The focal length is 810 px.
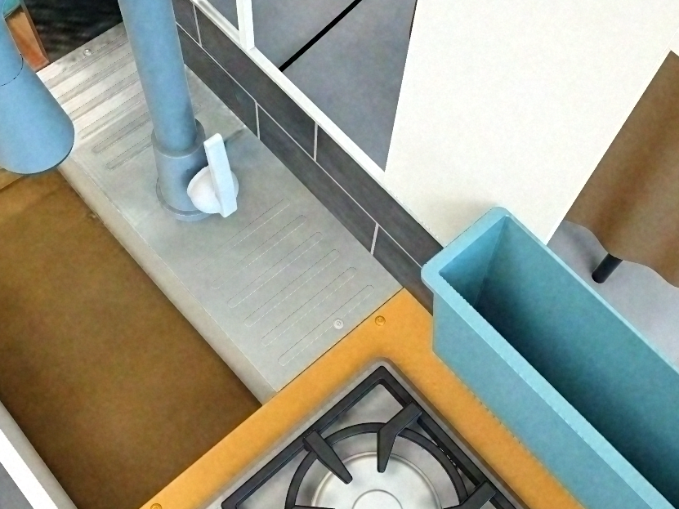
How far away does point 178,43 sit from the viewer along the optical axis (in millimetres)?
447

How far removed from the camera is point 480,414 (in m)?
0.54

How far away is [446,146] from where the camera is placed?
407 mm

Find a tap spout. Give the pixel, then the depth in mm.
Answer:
(0, 82), 392 mm

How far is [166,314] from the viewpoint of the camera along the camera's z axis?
25.92 inches

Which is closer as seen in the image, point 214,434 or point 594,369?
point 594,369

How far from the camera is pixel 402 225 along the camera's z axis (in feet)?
1.67

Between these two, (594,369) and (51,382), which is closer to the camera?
(594,369)

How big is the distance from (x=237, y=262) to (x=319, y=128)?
119mm

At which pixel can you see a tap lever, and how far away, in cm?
[207, 198], 52.9 cm

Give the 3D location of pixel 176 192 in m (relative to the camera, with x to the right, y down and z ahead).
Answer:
(-0.113, -0.043, 0.560)

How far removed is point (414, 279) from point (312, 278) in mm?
74

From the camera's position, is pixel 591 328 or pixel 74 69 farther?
pixel 74 69

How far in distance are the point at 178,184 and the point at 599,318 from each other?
0.29 m

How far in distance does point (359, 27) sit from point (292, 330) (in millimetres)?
903

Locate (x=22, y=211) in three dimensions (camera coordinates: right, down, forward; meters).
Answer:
(-0.272, -0.037, 0.695)

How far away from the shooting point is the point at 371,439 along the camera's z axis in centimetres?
51.3

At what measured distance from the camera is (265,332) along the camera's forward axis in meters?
0.55

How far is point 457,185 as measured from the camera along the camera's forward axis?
1.386 ft
